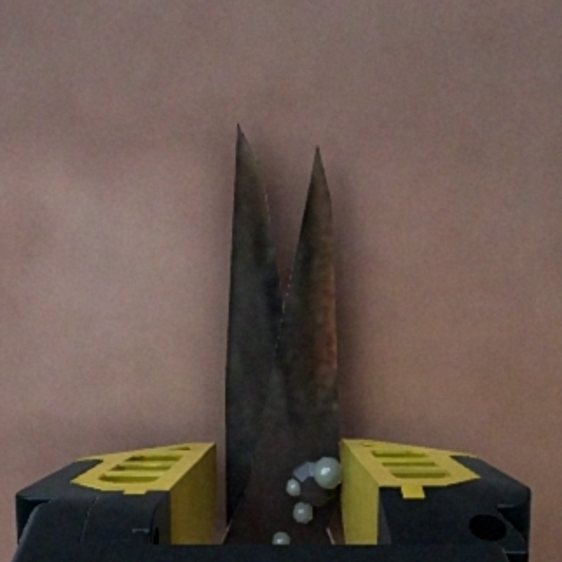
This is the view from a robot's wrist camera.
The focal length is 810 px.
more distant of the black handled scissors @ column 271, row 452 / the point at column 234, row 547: the black handled scissors @ column 271, row 452
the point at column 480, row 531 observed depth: 139 mm
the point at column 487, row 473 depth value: 158 mm
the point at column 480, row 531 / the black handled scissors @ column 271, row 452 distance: 72 mm
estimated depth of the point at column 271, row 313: 195 mm
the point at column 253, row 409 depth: 202 mm
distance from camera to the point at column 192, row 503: 172 mm
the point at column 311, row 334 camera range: 193 mm
